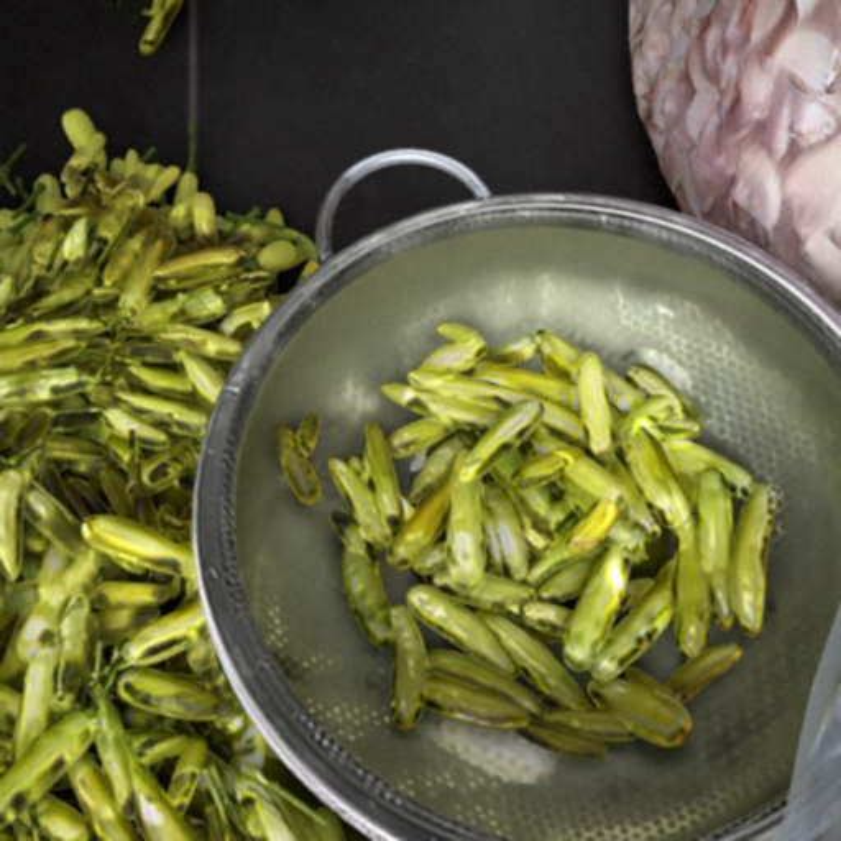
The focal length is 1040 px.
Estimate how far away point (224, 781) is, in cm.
34.6
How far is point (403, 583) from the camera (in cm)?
40.6
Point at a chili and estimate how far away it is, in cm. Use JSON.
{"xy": [593, 603], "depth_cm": 37.4}
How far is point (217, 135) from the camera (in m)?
0.52
